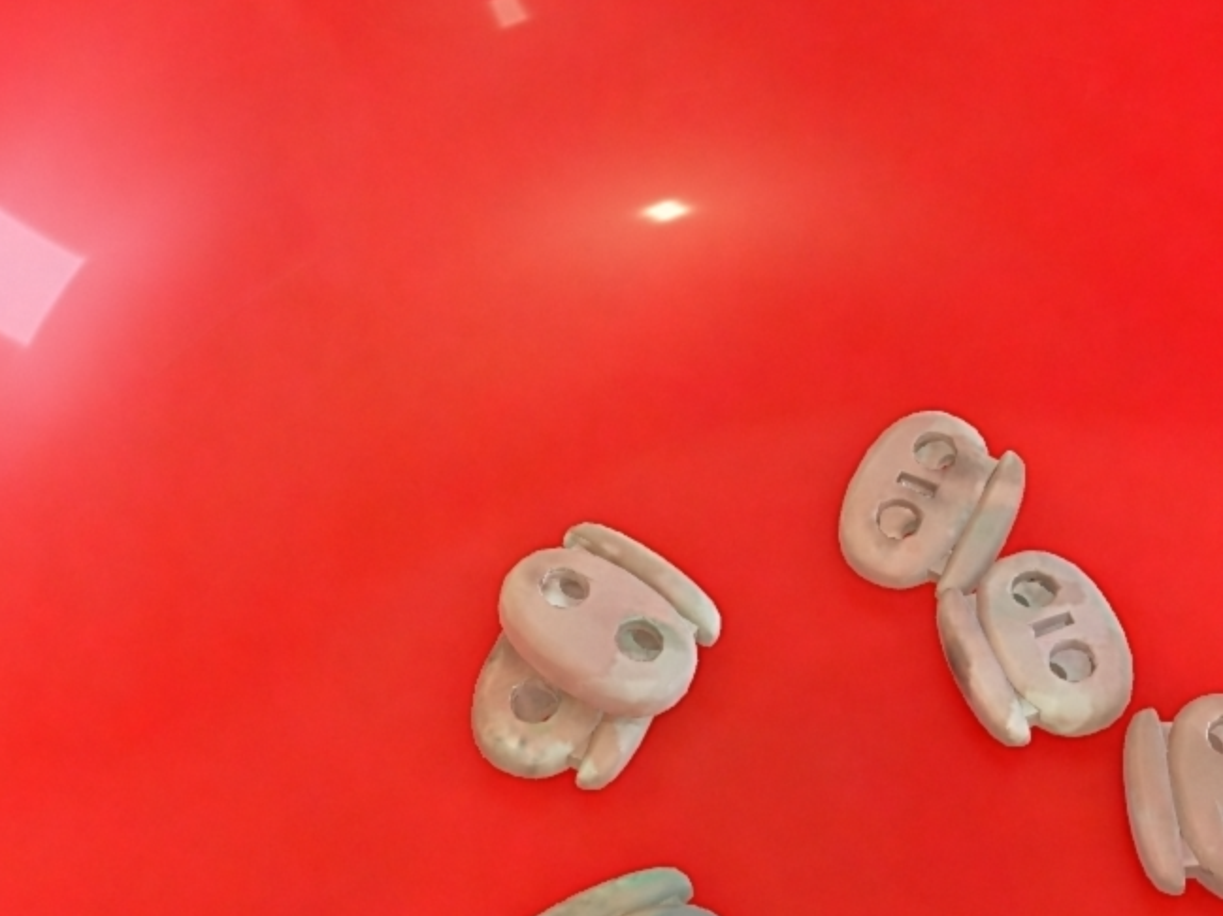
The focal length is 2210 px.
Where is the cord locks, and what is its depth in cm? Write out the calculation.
Location: (598, 628)
Edge pixels: (518, 561), (693, 678)
Apparent span = √((693 - 518)² + (678 - 561)²) = 211 px
Physical span ≈ 2.3 cm
Depth = focal length · physical span / apparent span = 2210 · 2.3 / 211 = 24.1 cm
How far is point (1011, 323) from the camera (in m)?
0.279
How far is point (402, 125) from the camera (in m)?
0.276
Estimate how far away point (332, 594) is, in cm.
25.1
